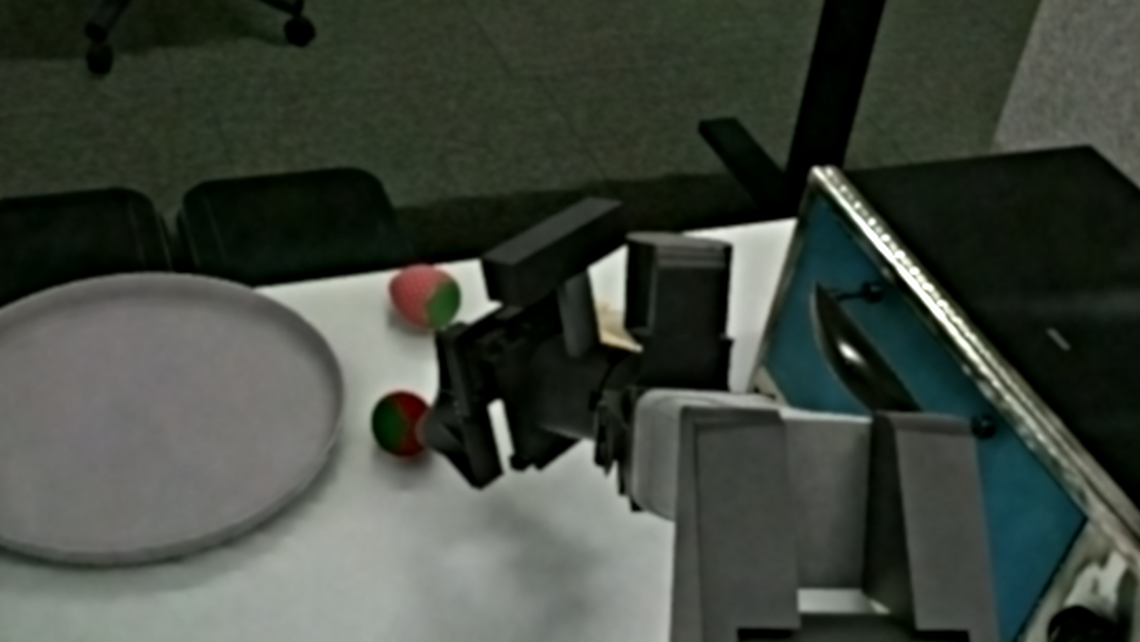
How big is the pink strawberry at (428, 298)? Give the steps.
Physical span ≈ 5.2 cm
Edges: (390, 298), (461, 298)
Span in the image = 461 - 390 = 71 px
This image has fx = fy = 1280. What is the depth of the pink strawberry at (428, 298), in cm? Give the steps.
Depth = focal length * physical span / span in the image = 1280 * 5.2 / 71 = 93.7 cm
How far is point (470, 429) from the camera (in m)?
0.728
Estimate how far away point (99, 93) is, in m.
2.228
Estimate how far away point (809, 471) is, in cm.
41.6
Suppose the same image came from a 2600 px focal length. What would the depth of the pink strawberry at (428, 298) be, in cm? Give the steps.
Depth = focal length * physical span / span in the image = 2600 * 5.2 / 71 = 190.4 cm
